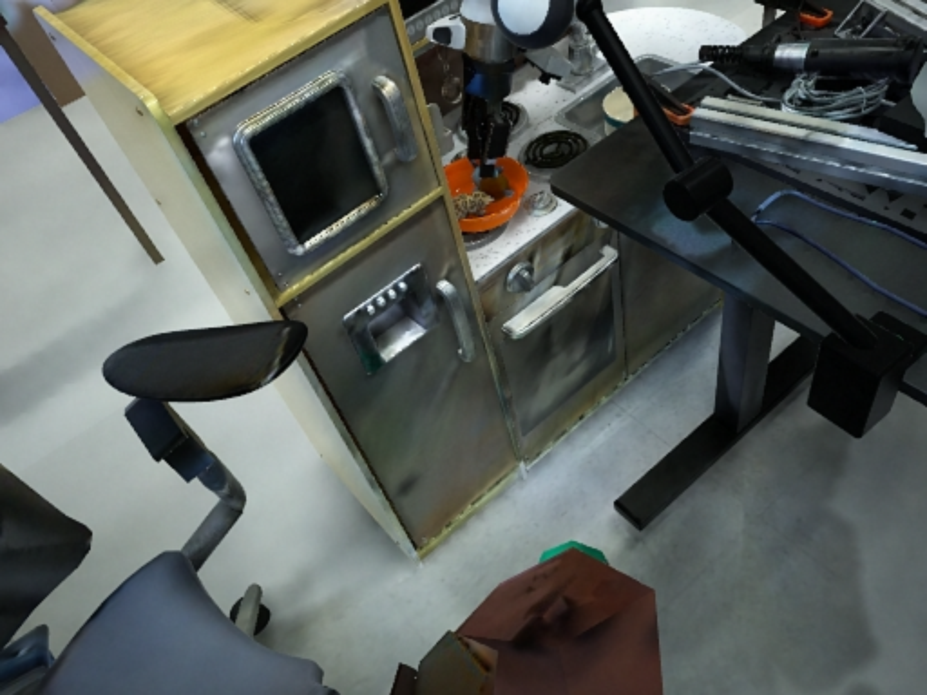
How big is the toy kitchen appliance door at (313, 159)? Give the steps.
True size ≈ 24.6 cm
Endpoints: (232, 207), (414, 101)
Apparent size = sqrt((414 - 232)^2 + (207 - 101)^2) = 211 px
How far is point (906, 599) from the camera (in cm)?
124.8
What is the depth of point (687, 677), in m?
1.240
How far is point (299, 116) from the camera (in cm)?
80.0
